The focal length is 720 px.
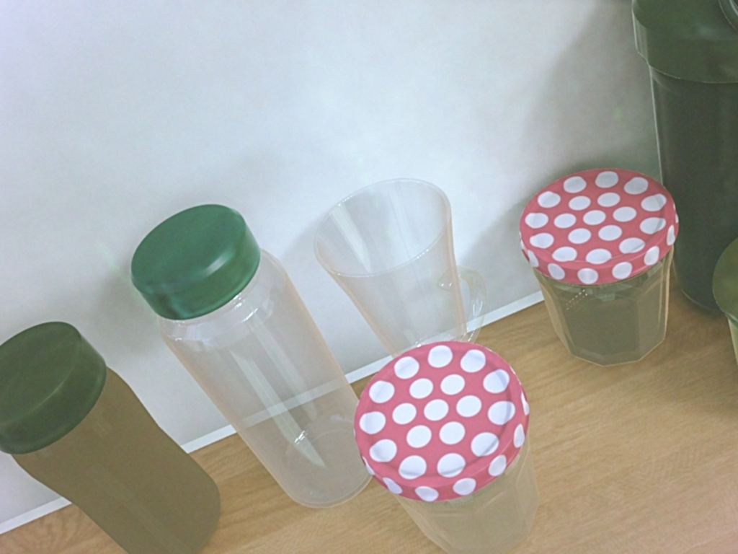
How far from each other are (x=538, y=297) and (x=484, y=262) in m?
0.06

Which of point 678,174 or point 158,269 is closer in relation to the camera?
point 158,269

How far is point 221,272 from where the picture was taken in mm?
316

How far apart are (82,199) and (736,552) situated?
371mm

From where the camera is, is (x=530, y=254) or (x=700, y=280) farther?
(x=700, y=280)

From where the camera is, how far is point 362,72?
1.214ft

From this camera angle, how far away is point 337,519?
0.43 metres

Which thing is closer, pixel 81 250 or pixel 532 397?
pixel 81 250

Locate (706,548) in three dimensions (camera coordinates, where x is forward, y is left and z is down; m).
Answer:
(0.352, -0.165, 0.133)

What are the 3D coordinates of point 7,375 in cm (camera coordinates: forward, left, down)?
(35.9, 18.0, 4.9)

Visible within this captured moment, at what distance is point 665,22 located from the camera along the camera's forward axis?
32.1cm

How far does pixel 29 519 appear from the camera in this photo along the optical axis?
509 millimetres

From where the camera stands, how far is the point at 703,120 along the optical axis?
344 millimetres

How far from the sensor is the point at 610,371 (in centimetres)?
44.0

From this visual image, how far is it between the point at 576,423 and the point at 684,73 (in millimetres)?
203

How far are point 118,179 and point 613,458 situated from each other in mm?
307

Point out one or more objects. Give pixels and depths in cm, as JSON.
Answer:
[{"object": "clear cup", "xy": [401, 236], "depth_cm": 41.4}]

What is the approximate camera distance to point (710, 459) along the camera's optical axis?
382mm
